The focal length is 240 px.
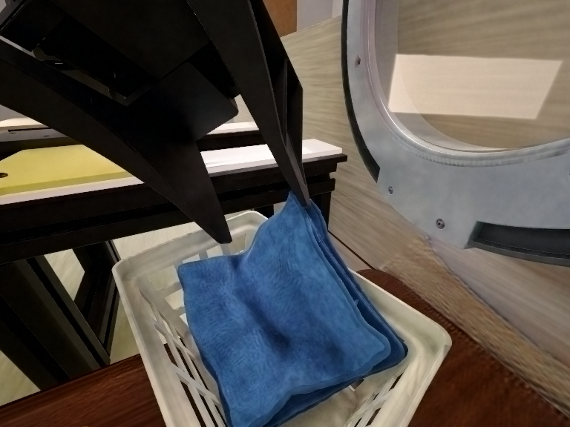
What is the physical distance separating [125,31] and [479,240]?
16.2cm

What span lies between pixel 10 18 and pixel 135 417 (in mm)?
185

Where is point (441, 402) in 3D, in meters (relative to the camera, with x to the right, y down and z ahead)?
(0.086, 0.104, 0.130)

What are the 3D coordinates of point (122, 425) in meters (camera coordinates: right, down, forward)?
(-0.084, 0.110, 0.123)

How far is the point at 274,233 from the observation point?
0.148 metres

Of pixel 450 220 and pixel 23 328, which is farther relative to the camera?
pixel 23 328

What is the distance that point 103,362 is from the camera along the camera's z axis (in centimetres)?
26.2

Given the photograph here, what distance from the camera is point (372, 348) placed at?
0.351 feet

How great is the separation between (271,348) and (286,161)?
10.2cm

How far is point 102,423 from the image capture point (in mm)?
123

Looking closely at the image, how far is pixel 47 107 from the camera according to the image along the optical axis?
9.3 cm

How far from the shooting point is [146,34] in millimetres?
96

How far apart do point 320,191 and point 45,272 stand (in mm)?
261

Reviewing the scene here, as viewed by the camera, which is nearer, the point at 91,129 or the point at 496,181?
the point at 496,181

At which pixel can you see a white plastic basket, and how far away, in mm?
(132, 286), 134 mm

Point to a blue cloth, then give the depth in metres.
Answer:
(263, 327), 0.142 metres

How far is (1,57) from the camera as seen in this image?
3.06 inches

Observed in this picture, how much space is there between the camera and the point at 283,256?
0.139 metres
